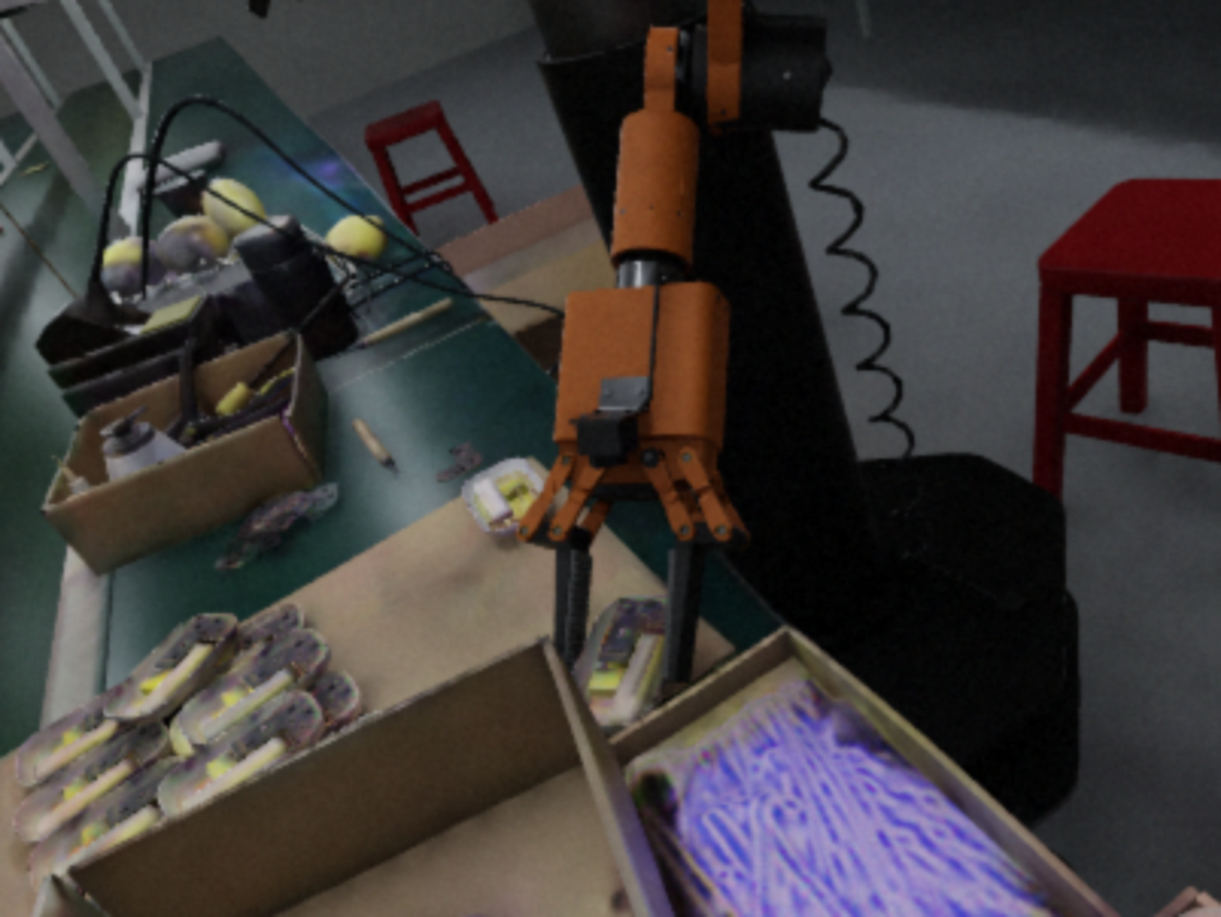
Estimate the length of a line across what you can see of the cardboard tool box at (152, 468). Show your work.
Physical size: about 24.7 cm
Opposite edges: (42, 516), (327, 394)
Apparent size = sqrt((327 - 42)^2 + (516 - 394)^2) = 310 px
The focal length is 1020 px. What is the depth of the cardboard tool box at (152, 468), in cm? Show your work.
Distance from the camera = focal length * physical size / apparent size = 1020 * 24.7 / 310 = 81.3 cm
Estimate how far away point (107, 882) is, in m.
0.36
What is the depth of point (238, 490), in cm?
81.8
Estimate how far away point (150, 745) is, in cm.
58.9
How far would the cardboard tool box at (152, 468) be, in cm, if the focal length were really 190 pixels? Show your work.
Distance from the camera = focal length * physical size / apparent size = 190 * 24.7 / 310 = 15.1 cm
